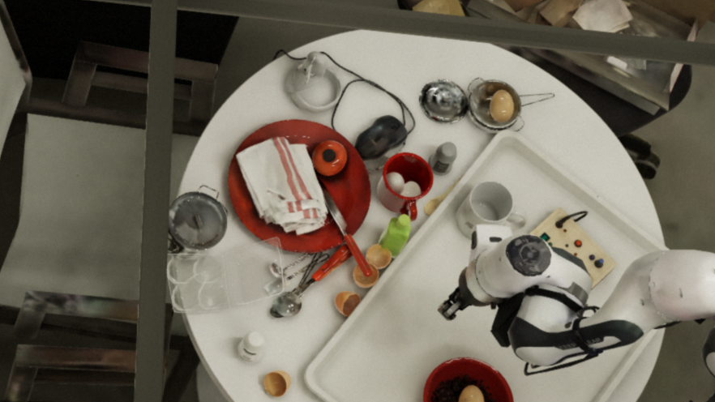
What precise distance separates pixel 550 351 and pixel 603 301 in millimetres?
594

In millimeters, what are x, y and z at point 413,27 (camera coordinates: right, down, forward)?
(52, -163, 2398)

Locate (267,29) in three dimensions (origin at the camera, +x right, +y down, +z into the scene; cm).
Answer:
(-19.5, -36.9, 548.3)

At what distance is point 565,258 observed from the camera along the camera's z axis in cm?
406.9

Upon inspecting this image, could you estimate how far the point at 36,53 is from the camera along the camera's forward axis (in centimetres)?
519.9

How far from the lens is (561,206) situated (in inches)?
182.69

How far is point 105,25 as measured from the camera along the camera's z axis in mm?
5084

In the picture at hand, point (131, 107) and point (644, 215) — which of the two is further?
point (131, 107)

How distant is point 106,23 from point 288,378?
41.12 inches

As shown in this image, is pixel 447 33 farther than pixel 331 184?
No

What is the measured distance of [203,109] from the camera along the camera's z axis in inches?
190.58

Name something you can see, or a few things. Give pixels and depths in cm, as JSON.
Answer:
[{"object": "clear plastic egg carton", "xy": [253, 268], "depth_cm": 444.0}, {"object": "white vr controller", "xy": [313, 64], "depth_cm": 451.0}, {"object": "white chair", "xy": [58, 229], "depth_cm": 481.8}, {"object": "grey tapered container", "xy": [445, 158], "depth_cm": 456.1}, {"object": "brown cardboard", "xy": [545, 16], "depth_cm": 493.1}, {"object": "green bottle", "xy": [396, 237], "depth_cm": 445.9}]

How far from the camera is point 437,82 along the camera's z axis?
468.0cm

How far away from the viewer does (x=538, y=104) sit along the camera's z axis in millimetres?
4717

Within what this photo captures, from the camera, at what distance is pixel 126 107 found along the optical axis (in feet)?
17.519

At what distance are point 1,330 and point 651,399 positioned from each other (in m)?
1.363

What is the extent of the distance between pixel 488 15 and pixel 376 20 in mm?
2460
